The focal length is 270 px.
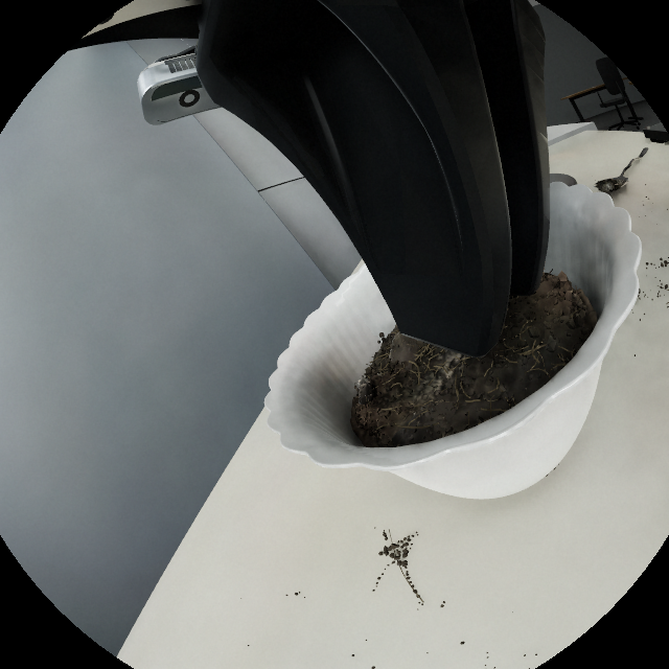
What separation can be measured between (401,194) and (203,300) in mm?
676

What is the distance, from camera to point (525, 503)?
0.070 metres

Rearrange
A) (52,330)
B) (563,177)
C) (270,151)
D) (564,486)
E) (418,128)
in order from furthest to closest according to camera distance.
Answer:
1. (270,151)
2. (52,330)
3. (563,177)
4. (564,486)
5. (418,128)

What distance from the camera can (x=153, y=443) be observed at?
0.431 meters

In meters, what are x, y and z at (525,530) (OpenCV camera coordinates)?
(0.069, 0.071, 0.061)

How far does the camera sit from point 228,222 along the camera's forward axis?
0.734 metres

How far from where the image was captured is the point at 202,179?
0.691 meters

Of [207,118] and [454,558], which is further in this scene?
[207,118]

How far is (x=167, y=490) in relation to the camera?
0.416 m

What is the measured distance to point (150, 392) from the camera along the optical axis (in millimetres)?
461

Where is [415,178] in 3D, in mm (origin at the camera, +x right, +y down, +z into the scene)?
(11, -21, 31)

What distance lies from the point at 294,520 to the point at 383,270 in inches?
6.32

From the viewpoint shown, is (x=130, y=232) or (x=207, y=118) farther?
(x=207, y=118)

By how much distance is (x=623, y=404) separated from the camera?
0.202ft

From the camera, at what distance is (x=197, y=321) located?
1.934ft

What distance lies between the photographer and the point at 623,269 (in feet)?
0.083

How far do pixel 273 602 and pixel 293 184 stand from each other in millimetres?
1400

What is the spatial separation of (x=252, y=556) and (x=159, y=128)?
111.1 cm

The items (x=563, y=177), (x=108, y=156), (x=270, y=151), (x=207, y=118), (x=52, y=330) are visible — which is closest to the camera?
(x=563, y=177)

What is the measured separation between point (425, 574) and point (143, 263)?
0.709 meters

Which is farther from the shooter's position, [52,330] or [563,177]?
[52,330]

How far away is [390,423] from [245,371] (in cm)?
62.6

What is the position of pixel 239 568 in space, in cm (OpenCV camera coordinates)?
(-6.3, 15.5, 12.2)
